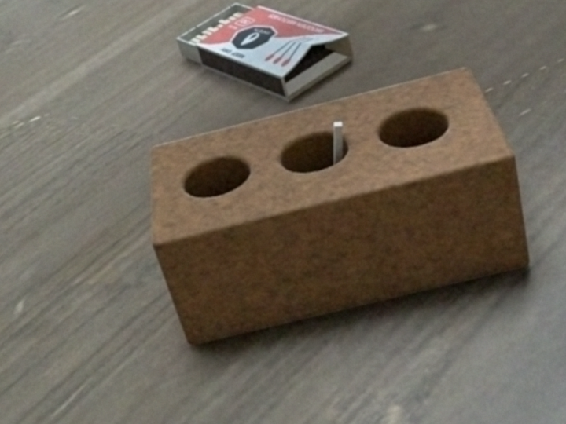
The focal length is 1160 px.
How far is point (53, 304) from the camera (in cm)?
37.2
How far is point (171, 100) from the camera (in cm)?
46.3
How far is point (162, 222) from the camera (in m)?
0.323
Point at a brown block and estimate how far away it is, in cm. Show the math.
Position in the image: (410, 151)
Opposite edges: (154, 252), (515, 161)
Size in pixels = √((515 − 154)² + (252 − 161)²) = 372 px
True size ≈ 9.9 cm
Distance = focal length × true size / size in pixels = 1160 × 9.9 / 372 = 30.9 cm
